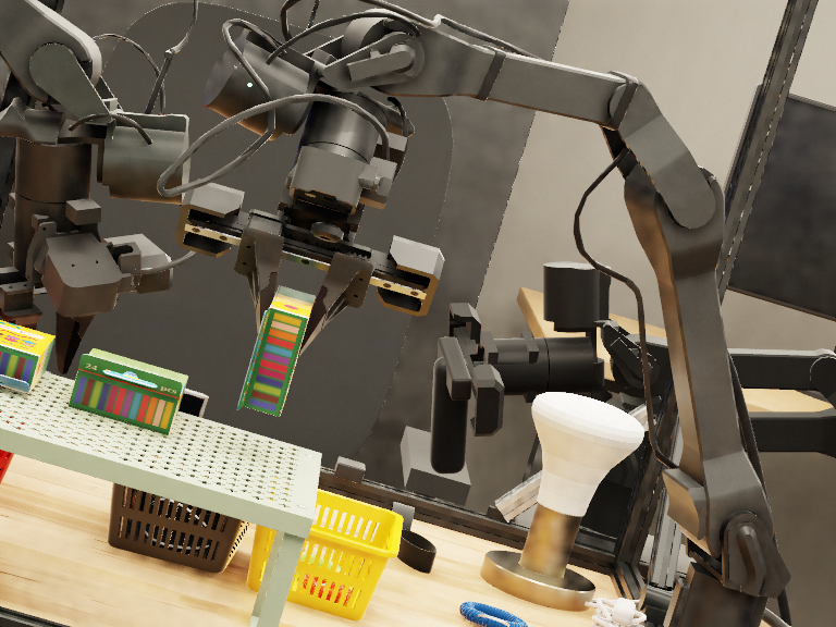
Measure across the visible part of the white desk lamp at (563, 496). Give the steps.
True span ≈ 18.0 cm
Edges: (531, 601), (594, 399)
Span in pixels = √((594 - 531)² + (601 - 399)²) = 212 px
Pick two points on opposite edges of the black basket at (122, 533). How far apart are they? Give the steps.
True span ≈ 9.9 cm
Edges: (110, 513), (236, 550)
Span in pixels = √((236 - 110)² + (550 - 513)²) = 131 px
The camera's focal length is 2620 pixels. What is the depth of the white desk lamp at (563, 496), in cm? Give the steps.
Distance = focal length · true span / span in pixels = 2620 · 18.0 / 212 = 222.5 cm
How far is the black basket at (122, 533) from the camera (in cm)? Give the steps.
Distance = focal length · true span / span in pixels = 2620 · 9.9 / 131 = 198.0 cm
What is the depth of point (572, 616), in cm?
221.0
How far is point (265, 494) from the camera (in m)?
1.69
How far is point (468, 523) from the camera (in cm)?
241.2
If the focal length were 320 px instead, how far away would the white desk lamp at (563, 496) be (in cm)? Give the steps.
Distance = focal length · true span / span in pixels = 320 · 18.0 / 212 = 27.2 cm
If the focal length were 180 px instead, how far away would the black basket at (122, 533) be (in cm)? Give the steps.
Distance = focal length · true span / span in pixels = 180 · 9.9 / 131 = 13.6 cm
